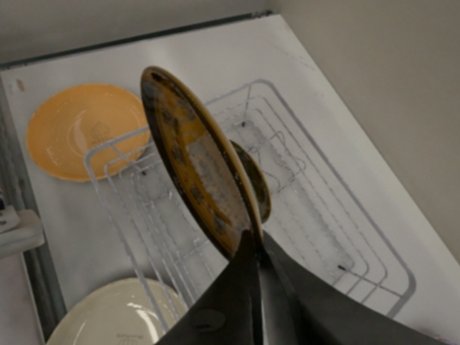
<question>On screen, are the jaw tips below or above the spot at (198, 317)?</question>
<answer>The jaw tips appear above the spot at (198, 317) in the photo.</answer>
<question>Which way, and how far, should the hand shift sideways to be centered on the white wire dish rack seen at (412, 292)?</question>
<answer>0.230 meters right, roughly.</answer>
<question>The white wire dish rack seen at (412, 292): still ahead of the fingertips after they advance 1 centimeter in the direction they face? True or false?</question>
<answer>true</answer>
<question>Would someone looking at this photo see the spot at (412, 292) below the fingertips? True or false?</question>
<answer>True.</answer>
